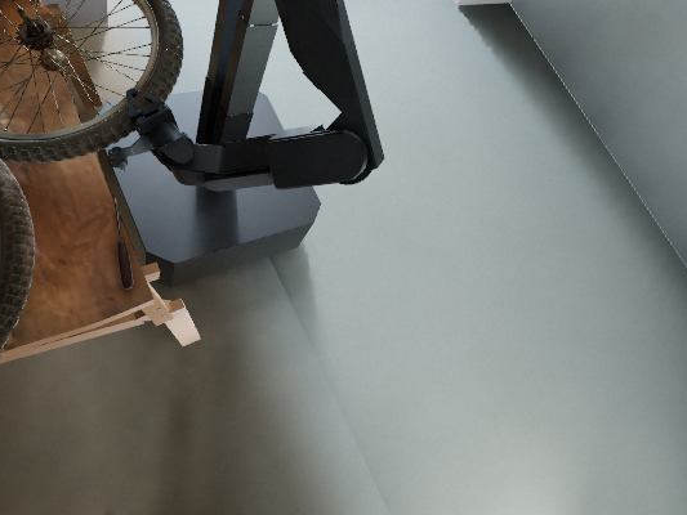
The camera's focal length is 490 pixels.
Q1. In three-dimensional space, how far apart are the dark handled screwdriver seen at x=124, y=262 and the silver wheel seen at x=56, y=59 (m)? Number only.
A1. 0.43

Q2. At what distance from the camera does the knobby tire seen at x=32, y=149 appear (m)? Number only.
A2. 0.87

Q3. Say the depth of the dark handled screwdriver seen at x=124, y=262. Measure in m. Number only.
A3. 0.93

Q4. Could you figure out which of point x=406, y=350 and the silver wheel seen at x=56, y=59 is farther away?
A4. point x=406, y=350

Q5. Please compare point x=445, y=147 and point x=459, y=505 and say which is nearer to the camera.
A5. point x=459, y=505

Q6. Which one is farther, camera-wise: point x=414, y=419 or point x=424, y=196?
A6. point x=424, y=196

Q7. Say the depth of point x=503, y=334. Measure in m. Number only.
A7. 2.10

Q8. So how far away from us is point x=495, y=218 in this picture (m)? Number only.
A8. 2.37

